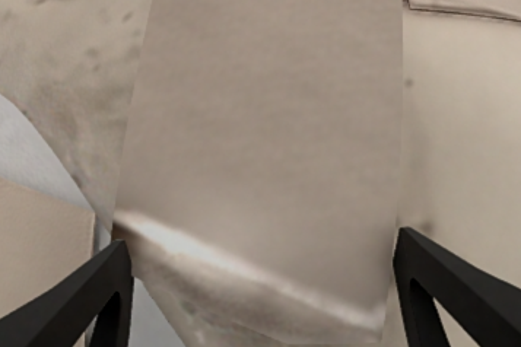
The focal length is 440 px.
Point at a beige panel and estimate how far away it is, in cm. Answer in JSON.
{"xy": [294, 57], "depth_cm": 14.0}
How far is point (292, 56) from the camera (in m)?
0.14
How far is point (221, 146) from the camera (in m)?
0.13
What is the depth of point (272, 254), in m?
0.12
